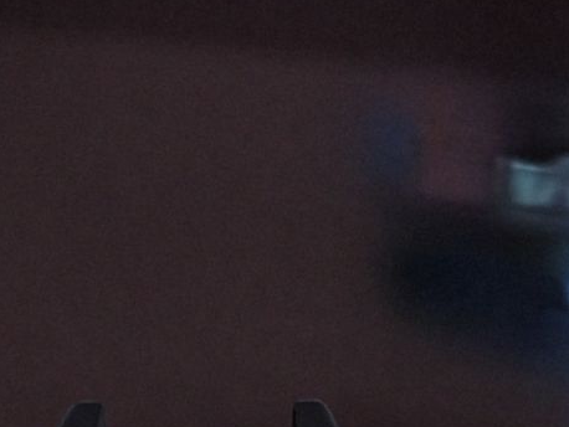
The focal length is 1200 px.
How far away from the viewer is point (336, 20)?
41.99 inches

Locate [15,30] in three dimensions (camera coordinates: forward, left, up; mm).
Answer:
(1050, 239, 163)

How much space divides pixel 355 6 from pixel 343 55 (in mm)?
50

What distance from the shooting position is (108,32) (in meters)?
1.053

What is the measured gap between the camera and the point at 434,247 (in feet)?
3.275

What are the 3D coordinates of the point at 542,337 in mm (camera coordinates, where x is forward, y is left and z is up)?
(977, -207, -99)

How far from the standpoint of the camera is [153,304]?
3.186ft

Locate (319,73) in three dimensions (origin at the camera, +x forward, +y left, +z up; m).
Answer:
(1.048, -0.031, 0.122)

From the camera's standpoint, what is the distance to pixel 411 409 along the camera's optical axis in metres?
0.952

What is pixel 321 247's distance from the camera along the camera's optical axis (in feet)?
3.261

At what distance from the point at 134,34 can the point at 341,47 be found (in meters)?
0.183

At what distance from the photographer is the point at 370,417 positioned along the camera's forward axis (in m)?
0.948

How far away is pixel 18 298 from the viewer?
96.8 cm

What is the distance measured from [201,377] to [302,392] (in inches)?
3.16

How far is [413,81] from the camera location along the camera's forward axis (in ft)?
3.442
